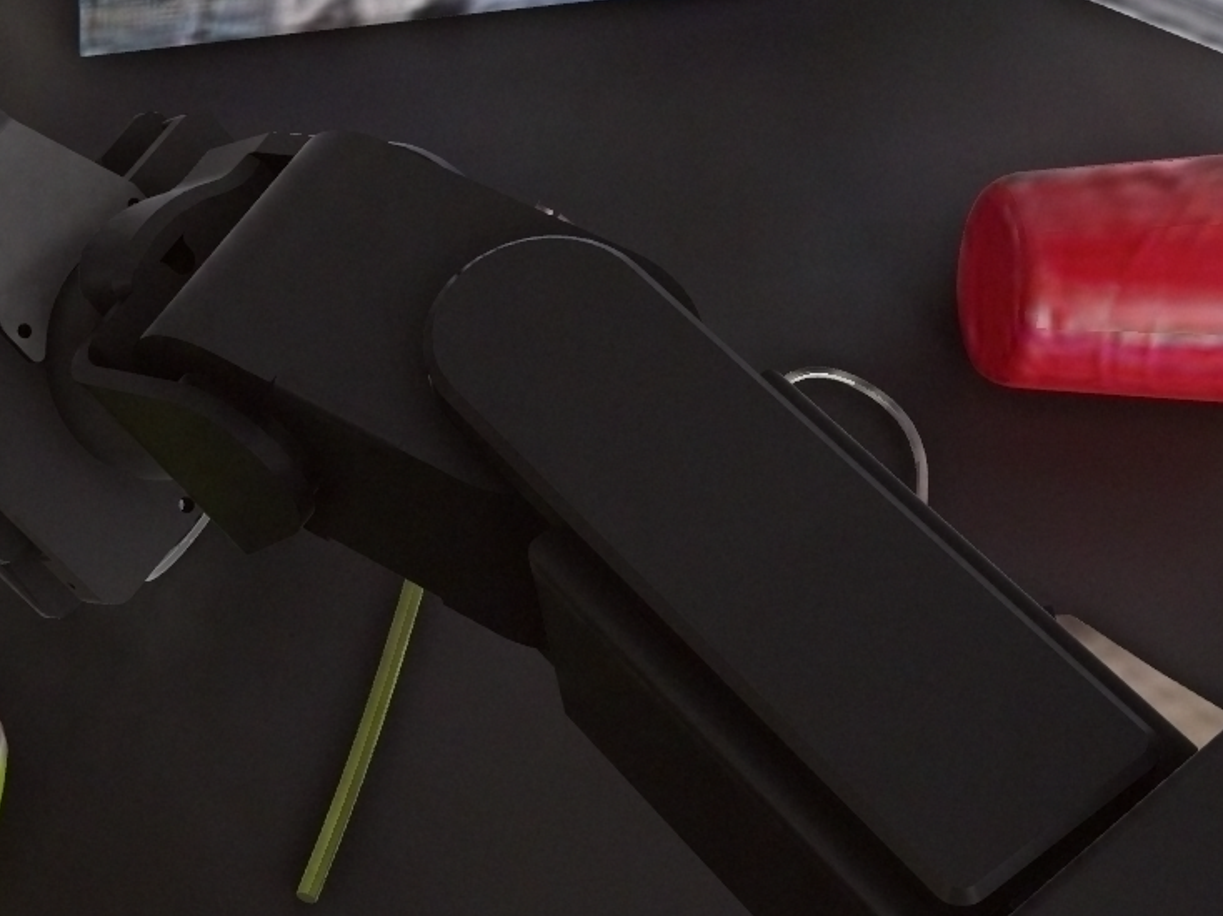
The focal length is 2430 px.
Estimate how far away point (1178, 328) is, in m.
0.677
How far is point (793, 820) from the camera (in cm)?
38.6
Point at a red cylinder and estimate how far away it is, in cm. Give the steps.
Position in the image: (1030, 300)
Opposite edges: (1138, 161), (1138, 396)
Span in the image = 396 - 161 = 235 px
True span ≈ 6.6 cm
Distance = focal length × true span / span in the image = 2430 × 6.6 / 235 = 68.2 cm
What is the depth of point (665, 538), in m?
0.404
